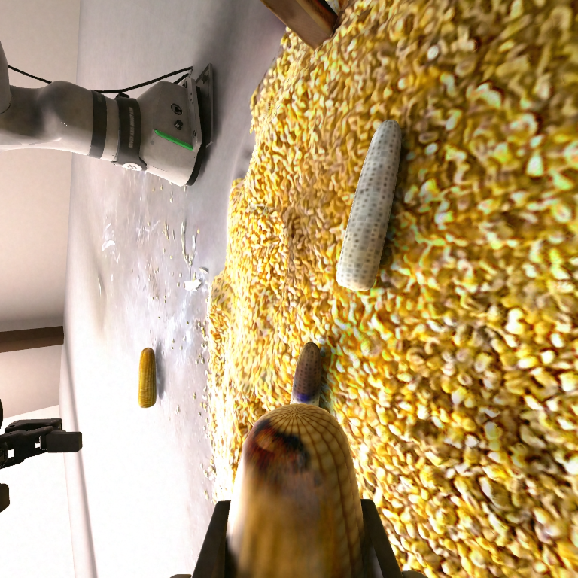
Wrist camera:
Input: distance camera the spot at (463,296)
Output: approximately 0.199 m
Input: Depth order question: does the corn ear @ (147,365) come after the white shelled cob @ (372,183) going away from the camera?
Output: yes
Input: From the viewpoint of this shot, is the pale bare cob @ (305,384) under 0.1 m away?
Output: no
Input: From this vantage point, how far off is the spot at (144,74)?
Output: approximately 0.886 m
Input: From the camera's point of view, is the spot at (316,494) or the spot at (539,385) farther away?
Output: the spot at (539,385)
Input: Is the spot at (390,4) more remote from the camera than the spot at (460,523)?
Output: yes
